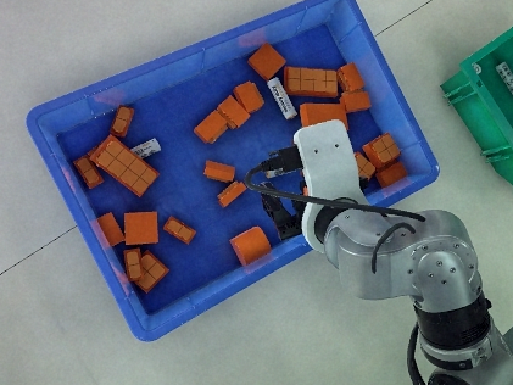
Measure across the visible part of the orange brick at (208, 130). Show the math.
Actual span ≈ 3.4 cm
Endpoints: (201, 138), (222, 117)
Apparent span = √((222 - 201)² + (138 - 117)²) = 30 px
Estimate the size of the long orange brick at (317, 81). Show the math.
Actual span ≈ 6.4 cm
Endpoints: (284, 80), (337, 83)
Apparent span = √((337 - 284)² + (83 - 80)²) = 53 px
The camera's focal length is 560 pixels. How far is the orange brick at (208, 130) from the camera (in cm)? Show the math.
Distance = focal length × actual span / apparent span = 560 × 3.4 / 30 = 63.5 cm
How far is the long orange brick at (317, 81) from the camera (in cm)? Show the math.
Distance = focal length × actual span / apparent span = 560 × 6.4 / 53 = 67.6 cm
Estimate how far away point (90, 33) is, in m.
0.609
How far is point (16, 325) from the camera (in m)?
0.549
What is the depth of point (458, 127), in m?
0.724
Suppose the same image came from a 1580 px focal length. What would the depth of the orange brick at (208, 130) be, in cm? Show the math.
Distance = focal length × actual span / apparent span = 1580 × 3.4 / 30 = 179.1 cm
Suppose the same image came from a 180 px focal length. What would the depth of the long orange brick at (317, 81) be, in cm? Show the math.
Distance = focal length × actual span / apparent span = 180 × 6.4 / 53 = 21.7 cm
